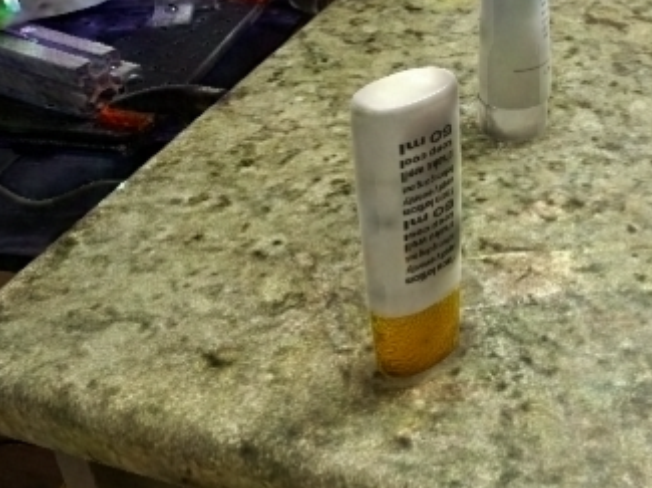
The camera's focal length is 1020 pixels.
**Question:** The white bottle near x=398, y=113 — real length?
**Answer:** Approximately 8.9 centimeters

